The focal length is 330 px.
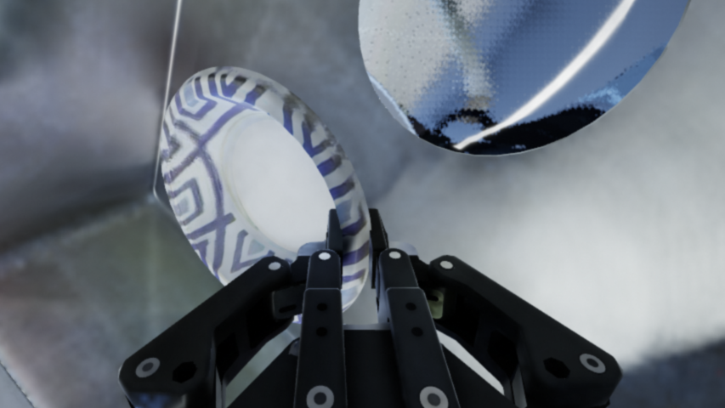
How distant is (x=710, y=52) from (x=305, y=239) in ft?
0.64

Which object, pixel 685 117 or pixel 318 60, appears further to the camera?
pixel 318 60

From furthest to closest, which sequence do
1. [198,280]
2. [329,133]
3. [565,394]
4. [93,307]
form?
[198,280] > [93,307] > [329,133] > [565,394]

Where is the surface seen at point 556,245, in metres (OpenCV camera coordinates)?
(0.085, 0.018, 0.155)

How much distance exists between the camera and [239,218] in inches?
9.12

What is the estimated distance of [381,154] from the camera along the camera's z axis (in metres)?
0.17

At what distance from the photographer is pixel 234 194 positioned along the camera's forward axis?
229 mm

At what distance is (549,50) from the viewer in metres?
0.12

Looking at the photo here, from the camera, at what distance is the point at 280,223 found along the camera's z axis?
221mm

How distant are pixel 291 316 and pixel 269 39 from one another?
14.6 centimetres

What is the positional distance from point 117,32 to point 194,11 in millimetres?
45

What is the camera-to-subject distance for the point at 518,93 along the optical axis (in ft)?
0.44

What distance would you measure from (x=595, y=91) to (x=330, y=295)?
4.64 inches

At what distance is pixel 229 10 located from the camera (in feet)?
0.59

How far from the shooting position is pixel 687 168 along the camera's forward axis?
12.3 cm

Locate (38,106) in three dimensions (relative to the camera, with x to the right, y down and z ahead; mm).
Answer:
(-184, -55, 170)

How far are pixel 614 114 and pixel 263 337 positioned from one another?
15.1cm

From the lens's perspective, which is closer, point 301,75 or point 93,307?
point 301,75

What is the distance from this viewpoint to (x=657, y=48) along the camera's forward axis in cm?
11.1

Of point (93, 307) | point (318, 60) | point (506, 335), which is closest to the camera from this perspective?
point (506, 335)

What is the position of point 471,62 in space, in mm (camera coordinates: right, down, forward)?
(44, -59, 137)

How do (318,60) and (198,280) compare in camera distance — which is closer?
(318,60)
